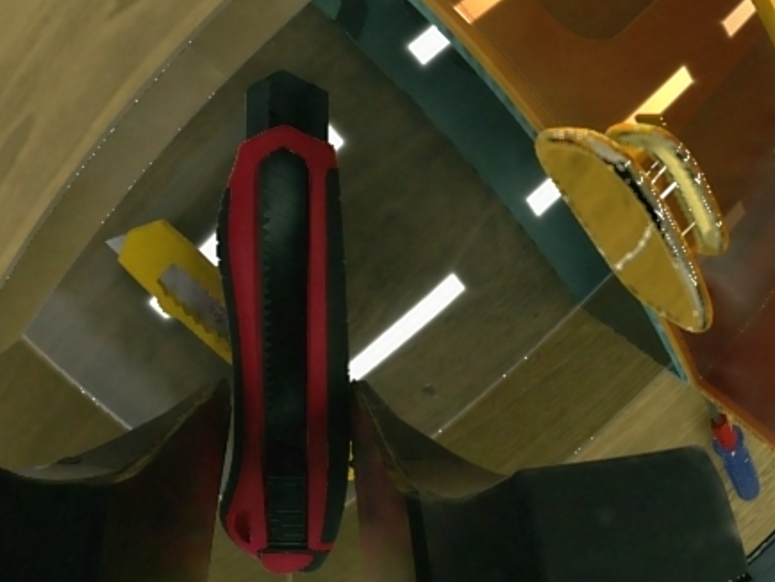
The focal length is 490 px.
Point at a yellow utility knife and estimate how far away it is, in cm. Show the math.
Location: (197, 275)
Edge pixels: (160, 310), (210, 260)
Span in pixels = √((210 − 160)² + (310 − 260)²) = 71 px
Physical span ≈ 2.5 cm
Depth = focal length × physical span ÷ span in pixels = 490 × 2.5 ÷ 71 = 17.3 cm
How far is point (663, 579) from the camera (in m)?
0.03
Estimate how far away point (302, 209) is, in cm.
12.4
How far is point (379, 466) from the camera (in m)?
0.09
